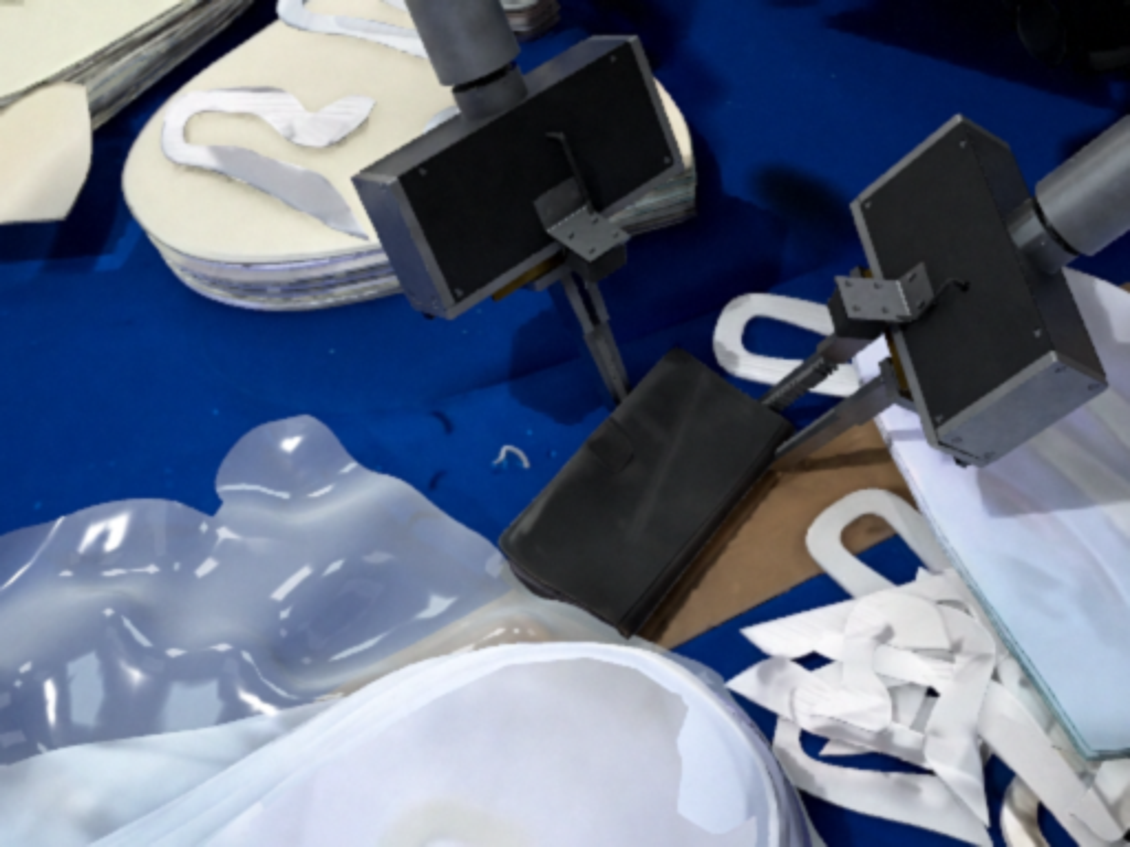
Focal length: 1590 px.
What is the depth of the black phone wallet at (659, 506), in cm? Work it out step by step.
Physical span ≈ 8.3 cm
Opposite edges: (583, 445), (706, 543)
Span in the image = √((706 - 583)² + (543 - 445)²) = 157 px
Distance = focal length × physical span / span in the image = 1590 × 8.3 / 157 = 84.1 cm
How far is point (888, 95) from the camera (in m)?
1.053
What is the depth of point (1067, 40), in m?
1.041
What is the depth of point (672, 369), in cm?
87.9
